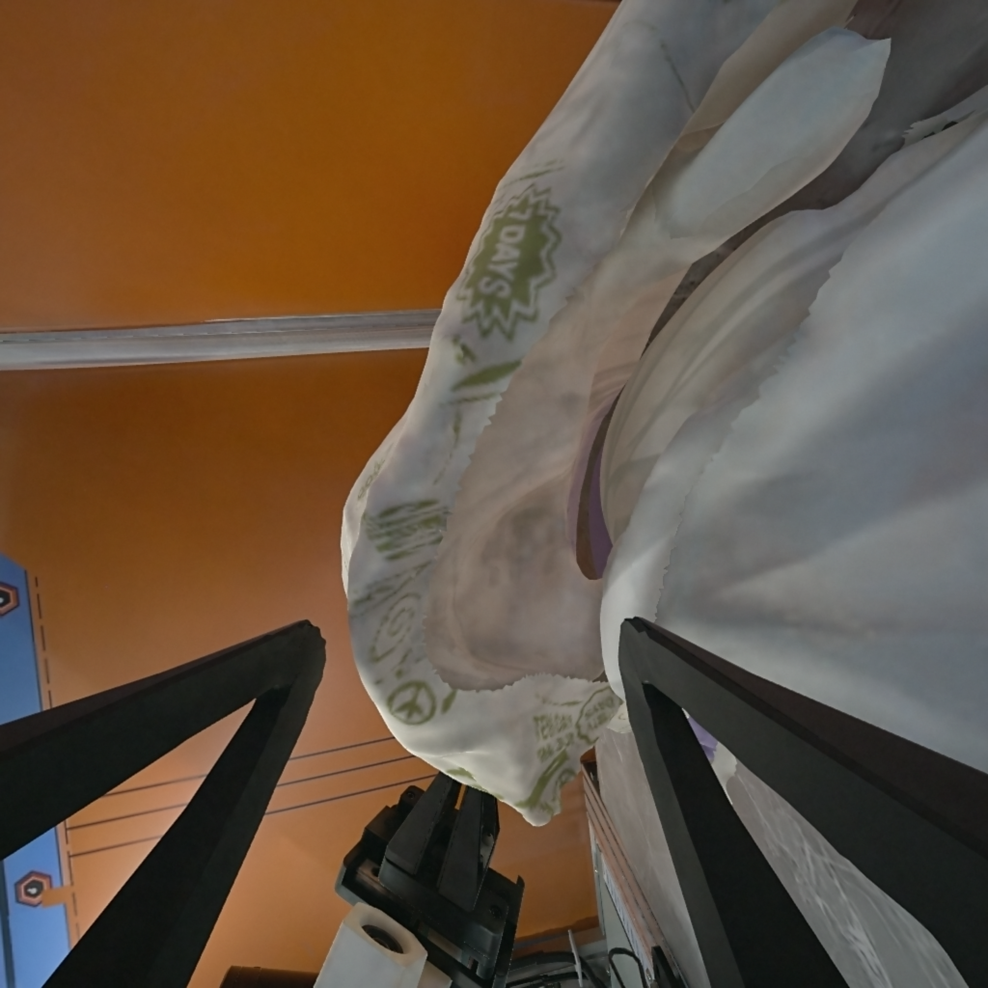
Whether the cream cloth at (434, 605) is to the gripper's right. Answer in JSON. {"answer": false}
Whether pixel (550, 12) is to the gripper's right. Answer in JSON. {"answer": true}
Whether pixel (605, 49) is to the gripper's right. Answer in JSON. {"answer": true}
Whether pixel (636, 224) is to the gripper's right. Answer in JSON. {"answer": true}
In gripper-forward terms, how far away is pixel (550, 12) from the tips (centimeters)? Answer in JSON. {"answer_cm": 20.9}
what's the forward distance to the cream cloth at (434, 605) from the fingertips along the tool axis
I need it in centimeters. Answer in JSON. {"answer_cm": 2.7}
